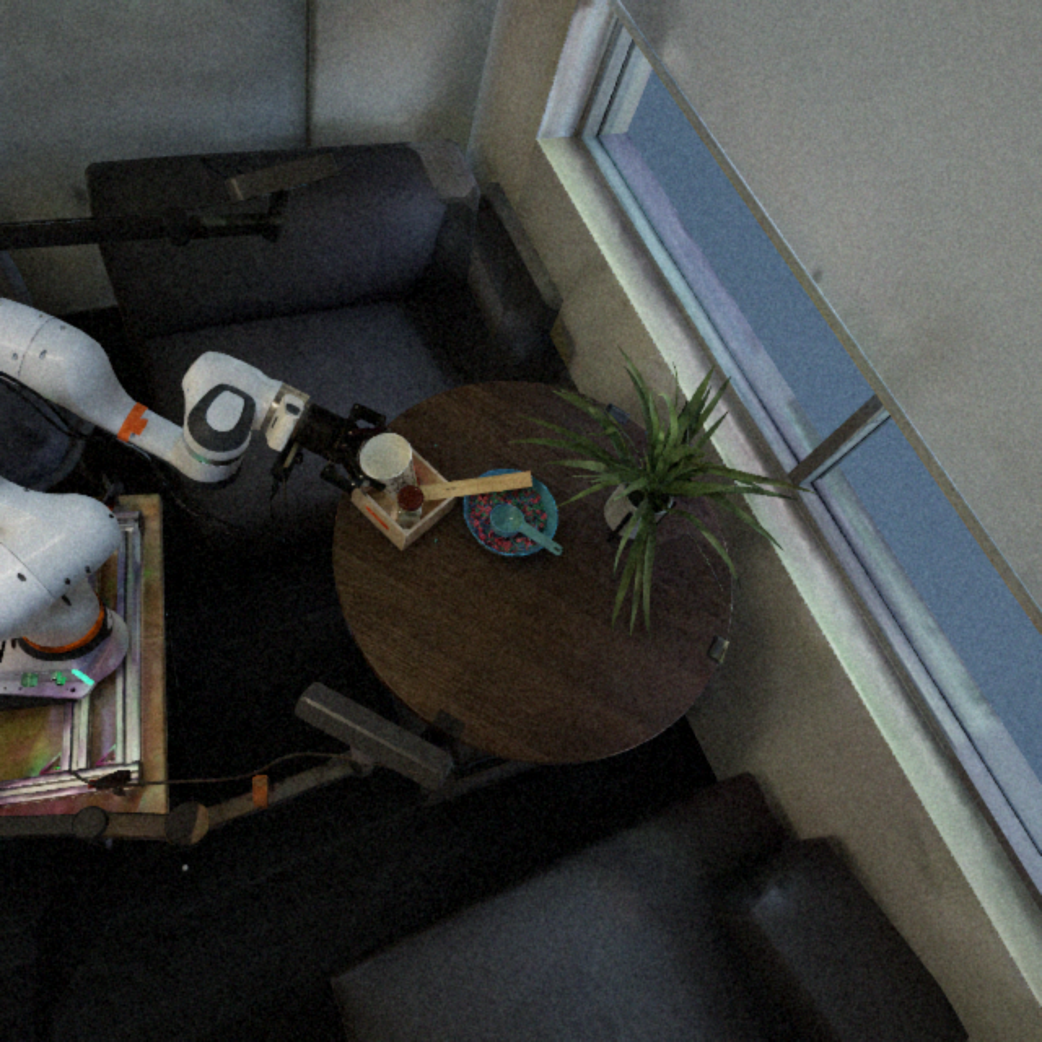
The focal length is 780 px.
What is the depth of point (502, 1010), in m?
1.668
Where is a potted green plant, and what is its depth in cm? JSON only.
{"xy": [647, 499], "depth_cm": 136.1}
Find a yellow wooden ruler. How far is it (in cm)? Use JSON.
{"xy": [497, 484], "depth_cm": 137.0}
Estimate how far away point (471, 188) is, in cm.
224.6
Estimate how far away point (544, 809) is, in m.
2.247
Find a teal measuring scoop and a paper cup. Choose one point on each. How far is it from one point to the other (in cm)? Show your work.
Teal measuring scoop: pixel (510, 521), depth ≈ 141.0 cm
Paper cup: pixel (385, 455), depth ≈ 134.4 cm
Offset across the image ≈ 24.5 cm
Depth offset = 141.0 - 134.4 = 6.6 cm
Distance = sqrt(offset across the image^2 + depth offset^2) = sqrt(24.5^2 + 6.6^2) = 25.4 cm
